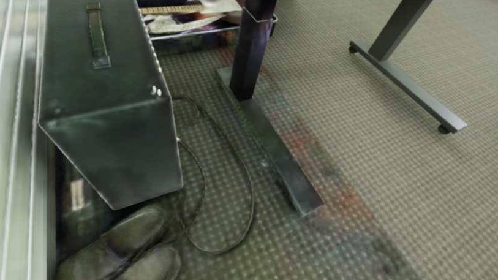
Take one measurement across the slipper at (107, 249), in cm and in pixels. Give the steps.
Real size ~ 9.8 cm
Opposite edges: (100, 238), (120, 268)
Apparent size = sqrt((120 - 100)**2 + (268 - 238)**2) = 36 px
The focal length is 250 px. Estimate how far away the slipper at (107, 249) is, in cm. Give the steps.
Depth = focal length * real size / apparent size = 250 * 9.8 / 36 = 68.1 cm
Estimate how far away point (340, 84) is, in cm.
123.9
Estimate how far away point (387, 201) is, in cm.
86.4
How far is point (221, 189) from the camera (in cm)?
80.6
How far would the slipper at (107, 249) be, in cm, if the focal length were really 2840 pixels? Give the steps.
Depth = focal length * real size / apparent size = 2840 * 9.8 / 36 = 773.1 cm
